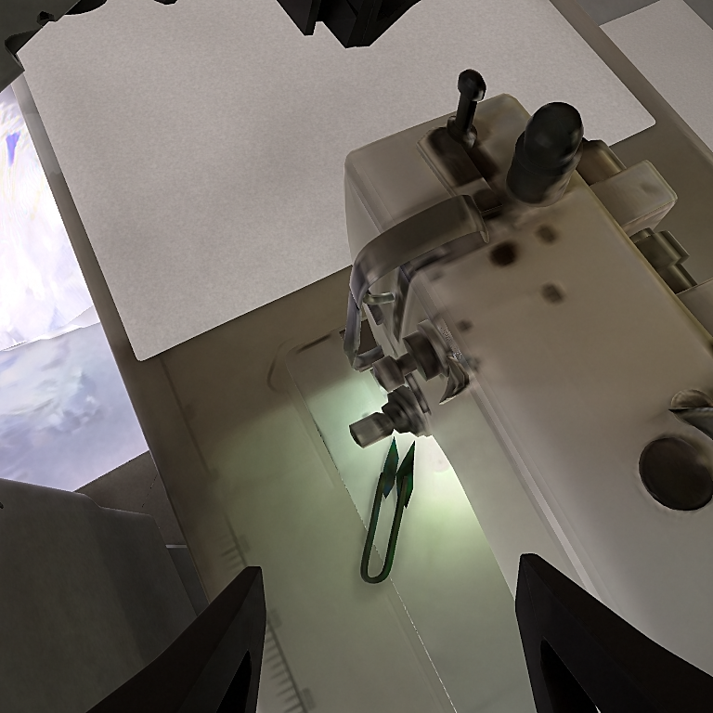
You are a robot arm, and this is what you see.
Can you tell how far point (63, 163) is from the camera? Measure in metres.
0.467
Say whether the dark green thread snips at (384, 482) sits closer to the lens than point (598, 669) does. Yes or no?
No
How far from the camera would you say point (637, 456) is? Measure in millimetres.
162
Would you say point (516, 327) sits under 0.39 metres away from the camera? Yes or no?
Yes
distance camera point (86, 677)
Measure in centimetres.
30.4
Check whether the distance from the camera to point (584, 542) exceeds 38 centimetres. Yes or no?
No
